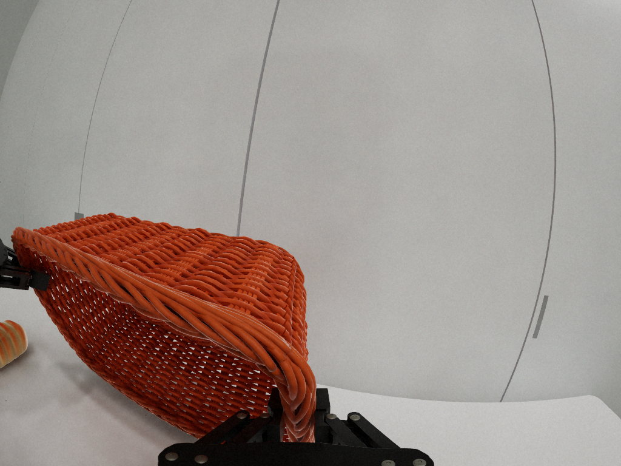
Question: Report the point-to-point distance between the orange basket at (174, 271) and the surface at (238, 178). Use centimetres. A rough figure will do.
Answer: 24 cm

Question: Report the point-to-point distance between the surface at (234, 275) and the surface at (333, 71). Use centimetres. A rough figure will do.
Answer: 30 cm

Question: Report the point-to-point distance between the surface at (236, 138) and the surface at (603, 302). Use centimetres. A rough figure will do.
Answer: 58 cm

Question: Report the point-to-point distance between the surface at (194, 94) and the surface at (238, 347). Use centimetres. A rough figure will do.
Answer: 40 cm

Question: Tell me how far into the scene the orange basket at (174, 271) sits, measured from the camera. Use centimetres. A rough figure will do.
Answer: 13 cm

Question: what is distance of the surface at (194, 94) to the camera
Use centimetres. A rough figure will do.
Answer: 36 cm

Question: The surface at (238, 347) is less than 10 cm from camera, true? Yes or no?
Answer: yes

